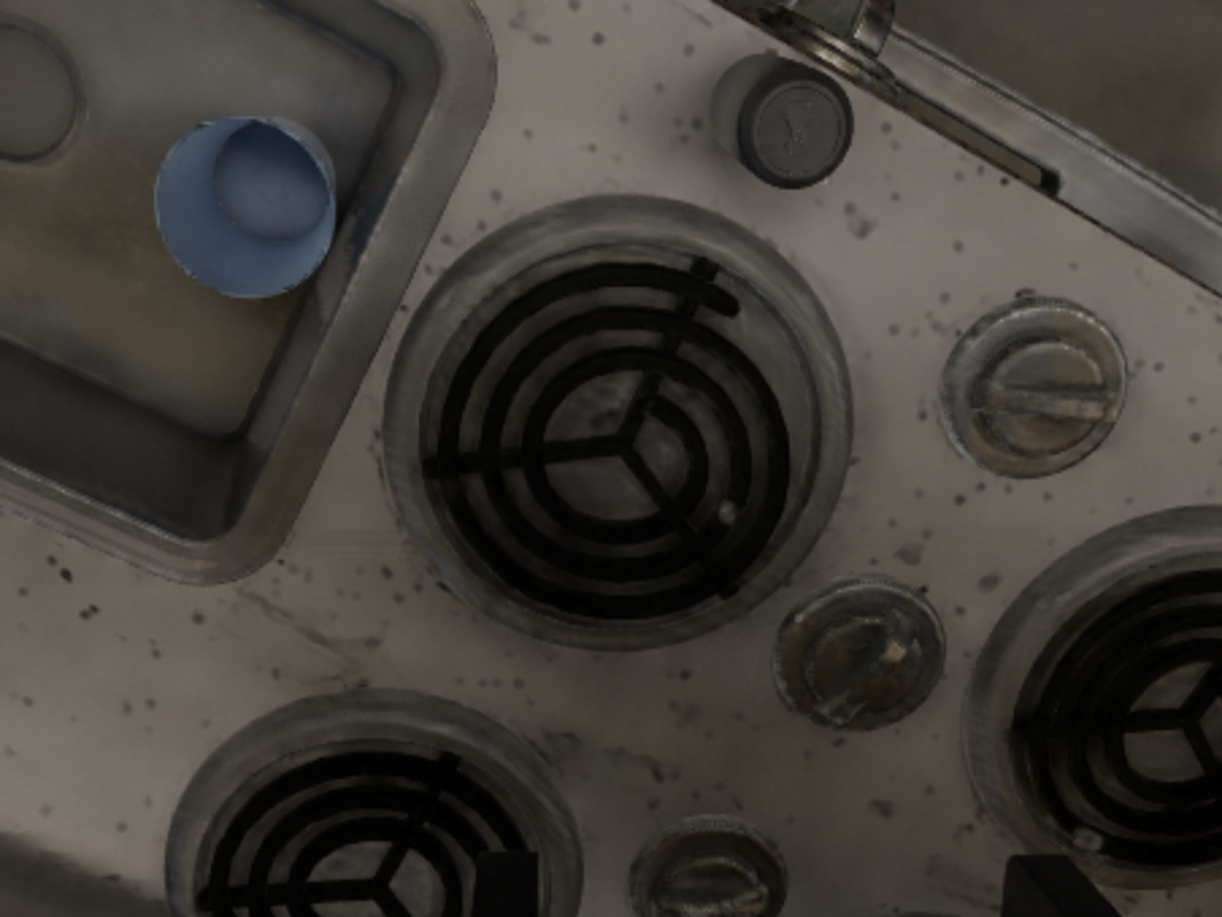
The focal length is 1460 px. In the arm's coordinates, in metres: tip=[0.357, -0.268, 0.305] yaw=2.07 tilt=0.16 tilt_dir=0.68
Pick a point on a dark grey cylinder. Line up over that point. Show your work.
Dark grey cylinder: at (782, 109)
Where the gripper would land: (607, 361)
Error right in the image: about 0.035 m
Error up in the image: about 0.069 m
Image right, in the arm's axes = (cos(yaw), sin(yaw)) = (cos(2.07), sin(2.07)) = (-0.479, 0.878)
Image up, in the arm's axes = (-sin(yaw), cos(yaw)) = (-0.878, -0.479)
Move = error right * image right + error up * image up = 0.035 * (-0.479, 0.878) + 0.069 * (-0.878, -0.479) = (-0.077, -0.002) m
New position = tip + move = (0.357, -0.268) + (-0.077, -0.002) = (0.280, -0.270) m
Distance to move = sqrt((-0.077)^2 + (-0.002)^2) = 0.077 m
Lined up before the move (within 0.02 m)? 0.077 >= 0.02, so no
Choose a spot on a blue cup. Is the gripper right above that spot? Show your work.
Blue cup: at (244, 198)
Where the gripper would land: (607, 361)
Error right in the image: about -0.108 m
Error up in the image: about 0.029 m
Image right, in the arm's axes = (cos(yaw), sin(yaw)) = (cos(2.07), sin(2.07)) = (-0.479, 0.878)
Image up, in the arm's axes = (-sin(yaw), cos(yaw)) = (-0.878, -0.479)
Move = error right * image right + error up * image up = -0.108 * (-0.479, 0.878) + 0.029 * (-0.878, -0.479) = (0.026, -0.109) m
New position = tip + move = (0.357, -0.268) + (0.026, -0.109) = (0.383, -0.377) m
Distance to move = sqrt(0.026^2 + (-0.109)^2) = 0.112 m
Lined up (within 0.02 m)? 0.112 >= 0.02, so no
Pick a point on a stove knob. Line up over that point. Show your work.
Stove knob: at (852, 677)
Where the gripper would land: (607, 361)
Error right in the image: about 0.077 m
Error up in the image: about -0.098 m
Image right, in the arm's axes = (cos(yaw), sin(yaw)) = (cos(2.07), sin(2.07)) = (-0.479, 0.878)
Image up, in the arm's axes = (-sin(yaw), cos(yaw)) = (-0.878, -0.479)
Move = error right * image right + error up * image up = 0.077 * (-0.479, 0.878) + (-0.098) * (-0.878, -0.479) = (0.049, 0.115) m
New position = tip + move = (0.357, -0.268) + (0.049, 0.115) = (0.406, -0.153) m
Distance to move = sqrt(0.049^2 + 0.115^2) = 0.125 m
Lined up before the move (within 0.02 m)? 0.125 >= 0.02, so no
